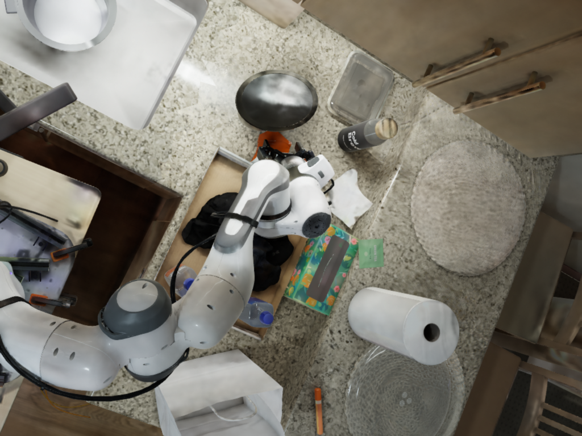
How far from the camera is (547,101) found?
877mm

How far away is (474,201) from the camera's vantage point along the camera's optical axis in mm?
1607

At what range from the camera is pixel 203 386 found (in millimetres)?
1235

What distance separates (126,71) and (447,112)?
89.9 cm

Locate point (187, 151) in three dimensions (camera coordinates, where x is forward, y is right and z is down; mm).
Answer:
(1448, -267, -173)

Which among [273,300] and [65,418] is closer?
[273,300]

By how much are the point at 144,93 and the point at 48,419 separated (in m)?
1.350

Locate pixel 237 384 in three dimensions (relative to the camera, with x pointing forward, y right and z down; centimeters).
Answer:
(122.2, -11.7, 36.3)

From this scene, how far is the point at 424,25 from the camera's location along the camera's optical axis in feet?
2.711

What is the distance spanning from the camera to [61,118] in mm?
1344

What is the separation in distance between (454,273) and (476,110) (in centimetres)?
69.2

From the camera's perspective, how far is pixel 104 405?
1.379 metres

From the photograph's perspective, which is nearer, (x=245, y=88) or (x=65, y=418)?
(x=245, y=88)

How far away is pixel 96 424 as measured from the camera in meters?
2.179

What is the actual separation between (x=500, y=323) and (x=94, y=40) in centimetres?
162.0

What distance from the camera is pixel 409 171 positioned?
1.540 meters
